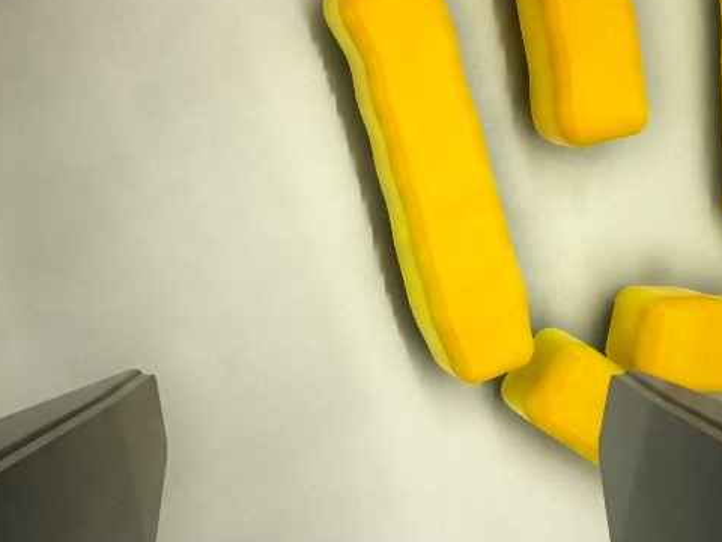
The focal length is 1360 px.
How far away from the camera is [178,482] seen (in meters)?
0.18

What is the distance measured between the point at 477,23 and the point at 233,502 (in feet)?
0.23

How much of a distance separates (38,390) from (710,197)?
0.311ft

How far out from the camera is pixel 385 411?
182 mm

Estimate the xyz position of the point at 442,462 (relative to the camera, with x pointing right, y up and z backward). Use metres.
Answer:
(0.011, -0.026, -0.186)

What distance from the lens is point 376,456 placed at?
0.18 meters

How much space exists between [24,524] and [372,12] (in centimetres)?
9.3

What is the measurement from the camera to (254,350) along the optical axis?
0.18 metres

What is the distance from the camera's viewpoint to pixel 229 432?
0.18 m

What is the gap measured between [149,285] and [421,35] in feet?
0.15

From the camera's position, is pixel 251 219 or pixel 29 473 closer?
pixel 29 473

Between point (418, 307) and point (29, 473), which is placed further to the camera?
point (418, 307)

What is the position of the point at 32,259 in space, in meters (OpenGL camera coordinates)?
(-0.040, 0.001, -0.168)

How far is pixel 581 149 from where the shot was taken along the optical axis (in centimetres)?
18.4

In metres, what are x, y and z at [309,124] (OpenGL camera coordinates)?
(-0.007, 0.019, -0.174)

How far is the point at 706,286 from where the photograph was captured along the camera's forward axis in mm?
192

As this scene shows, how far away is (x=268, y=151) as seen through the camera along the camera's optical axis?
0.17 meters

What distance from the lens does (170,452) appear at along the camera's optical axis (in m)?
0.18

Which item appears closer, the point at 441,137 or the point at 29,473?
the point at 29,473

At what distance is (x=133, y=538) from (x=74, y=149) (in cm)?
6.6
